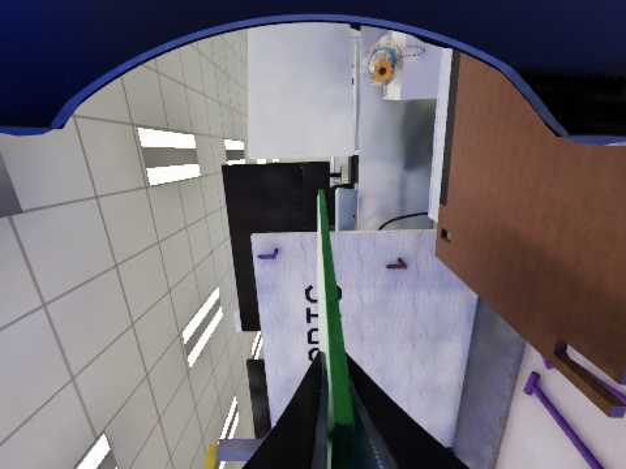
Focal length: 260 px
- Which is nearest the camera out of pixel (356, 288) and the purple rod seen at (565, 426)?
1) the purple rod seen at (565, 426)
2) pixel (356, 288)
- 1
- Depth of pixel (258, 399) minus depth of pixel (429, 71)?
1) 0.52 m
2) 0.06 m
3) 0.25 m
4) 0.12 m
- 1
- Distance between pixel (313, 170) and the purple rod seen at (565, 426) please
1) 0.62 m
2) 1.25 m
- 1
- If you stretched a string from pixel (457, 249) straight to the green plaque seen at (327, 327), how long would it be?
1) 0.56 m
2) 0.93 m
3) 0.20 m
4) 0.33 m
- 3
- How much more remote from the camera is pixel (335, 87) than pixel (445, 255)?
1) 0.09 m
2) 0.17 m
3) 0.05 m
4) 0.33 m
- 4
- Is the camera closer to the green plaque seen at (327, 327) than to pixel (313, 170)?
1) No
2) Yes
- 2
